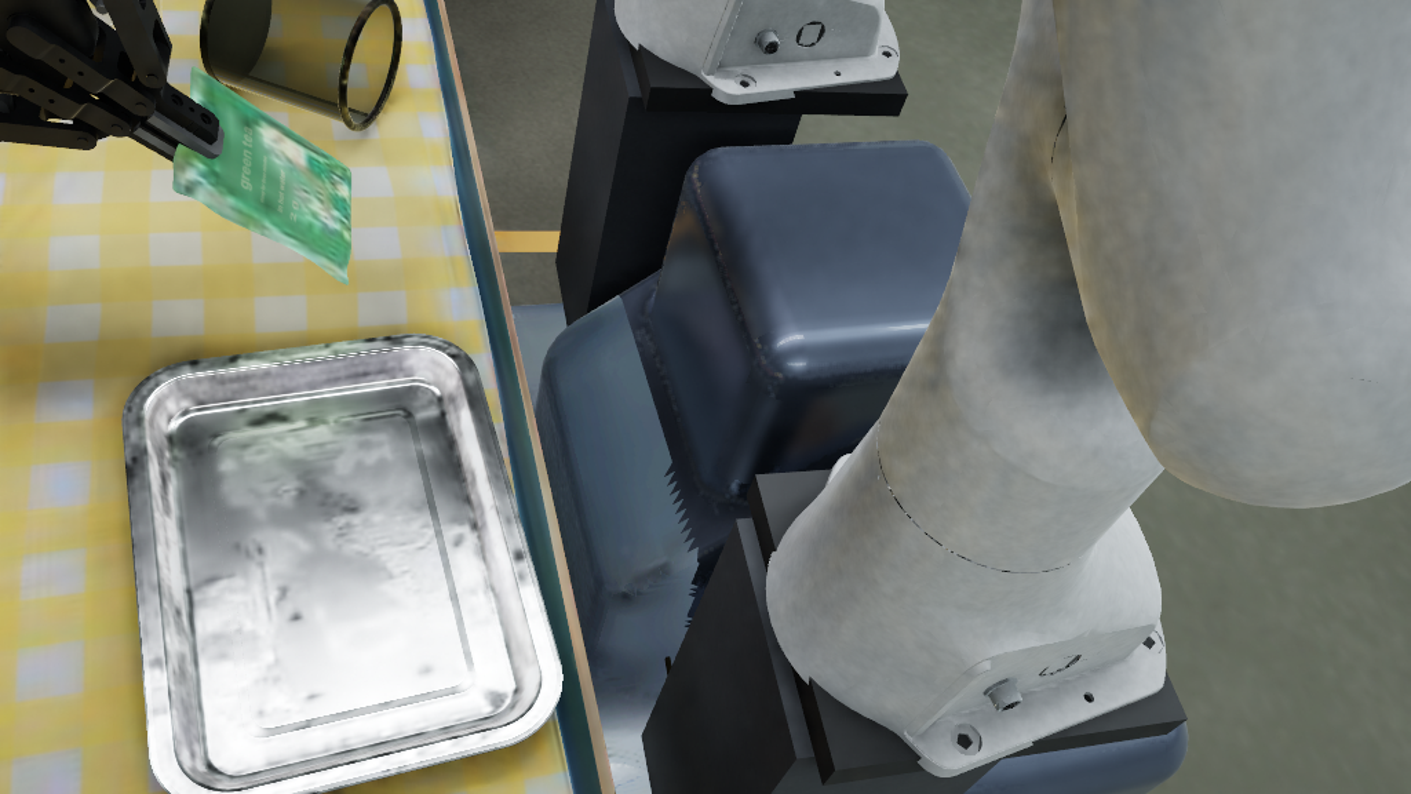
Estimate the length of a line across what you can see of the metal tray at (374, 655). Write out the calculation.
True size ≈ 18.5 cm
Edges: (136, 591), (527, 543)
Apparent size = √((527 - 136)² + (591 - 543)²) = 394 px
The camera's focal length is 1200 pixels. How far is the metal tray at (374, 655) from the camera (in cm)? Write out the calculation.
Distance from the camera = focal length × true size / apparent size = 1200 × 18.5 / 394 = 56.3 cm
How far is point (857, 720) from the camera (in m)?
0.600
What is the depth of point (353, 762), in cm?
53.7
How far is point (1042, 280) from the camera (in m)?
0.451
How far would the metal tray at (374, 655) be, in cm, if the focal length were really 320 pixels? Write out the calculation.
Distance from the camera = focal length × true size / apparent size = 320 × 18.5 / 394 = 15.0 cm
